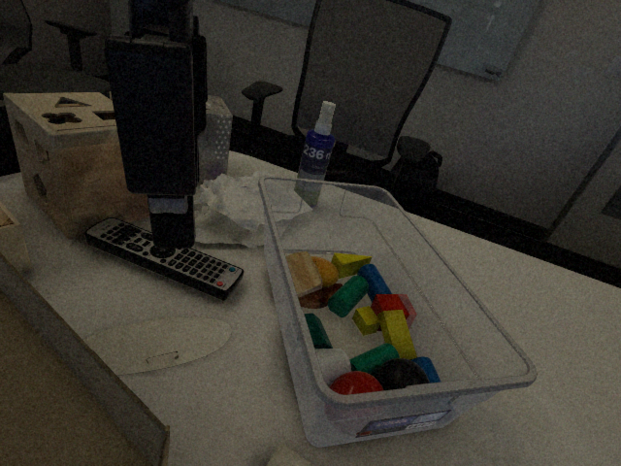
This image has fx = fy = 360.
Q1. Pick the nearer of the black silver remote control at (x=143, y=251) and the spray bottle at (x=312, y=168).
(A) the spray bottle (B) the black silver remote control
A1. B

Q2. Find the distance between the spot at (x=52, y=78) and the camera.
(A) 269 cm (B) 166 cm (C) 102 cm (D) 437 cm
A2. B

Q3. Tell me if the spot at (x=485, y=272) is nearer to the camera than 30 cm.
(A) No (B) Yes
A3. A

Q4. Which has the lower depth value, the spot at (x=140, y=72) or the spot at (x=150, y=216)?
(A) the spot at (x=140, y=72) (B) the spot at (x=150, y=216)
A4. A

Q5. What is the distance between the camera and the spot at (x=531, y=322)?
(A) 54 cm (B) 5 cm (C) 12 cm (D) 25 cm
A5. A

